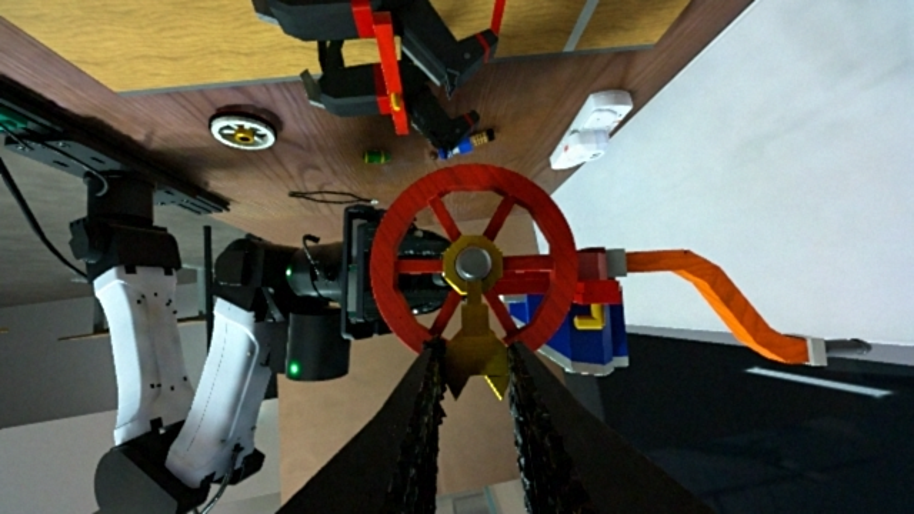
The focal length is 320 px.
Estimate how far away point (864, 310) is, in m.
0.289
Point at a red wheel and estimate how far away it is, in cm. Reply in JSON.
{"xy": [561, 250], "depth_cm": 11.0}
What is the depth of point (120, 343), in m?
0.372
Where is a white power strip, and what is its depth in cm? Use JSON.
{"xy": [626, 104], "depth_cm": 45.4}
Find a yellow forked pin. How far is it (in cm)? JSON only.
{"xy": [476, 336], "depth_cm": 9.2}
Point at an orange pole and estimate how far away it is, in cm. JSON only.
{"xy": [707, 279], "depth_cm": 17.6}
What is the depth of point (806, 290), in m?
0.331
